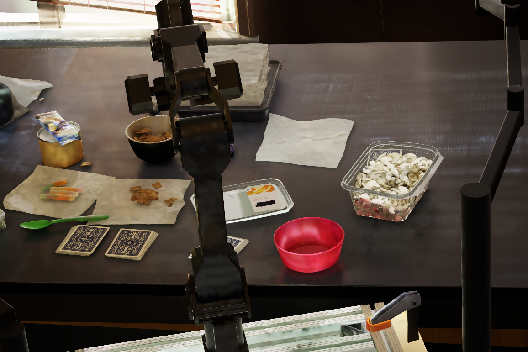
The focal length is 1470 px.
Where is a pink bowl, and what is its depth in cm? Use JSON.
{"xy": [313, 242], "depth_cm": 252.4}
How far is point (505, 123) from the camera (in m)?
1.90
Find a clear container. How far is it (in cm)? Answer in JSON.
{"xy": [428, 152], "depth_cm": 265.0}
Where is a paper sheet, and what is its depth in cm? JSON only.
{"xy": [31, 189], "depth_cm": 277.1}
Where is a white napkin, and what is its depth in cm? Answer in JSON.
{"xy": [306, 142], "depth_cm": 284.6}
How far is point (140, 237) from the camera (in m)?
2.59
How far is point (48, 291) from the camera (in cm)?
250.3
